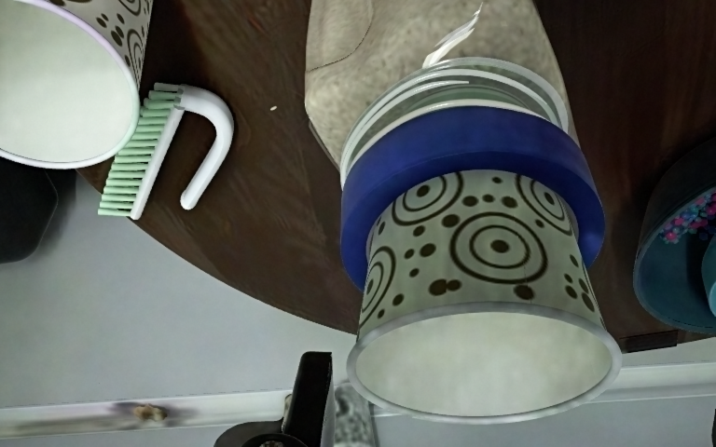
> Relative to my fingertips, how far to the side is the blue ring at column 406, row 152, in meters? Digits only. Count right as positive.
-0.024
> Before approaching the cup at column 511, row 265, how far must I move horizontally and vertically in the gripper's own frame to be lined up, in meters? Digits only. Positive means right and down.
0.005, -0.014
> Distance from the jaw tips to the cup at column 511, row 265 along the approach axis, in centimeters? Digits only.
3.6
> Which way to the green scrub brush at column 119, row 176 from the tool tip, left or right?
left
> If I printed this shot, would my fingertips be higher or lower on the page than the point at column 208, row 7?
Lower
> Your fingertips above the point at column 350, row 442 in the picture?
Yes
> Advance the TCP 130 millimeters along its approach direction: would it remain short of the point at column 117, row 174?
Yes
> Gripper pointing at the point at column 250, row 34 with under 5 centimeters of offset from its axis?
No
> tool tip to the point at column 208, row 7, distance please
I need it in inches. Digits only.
11.2
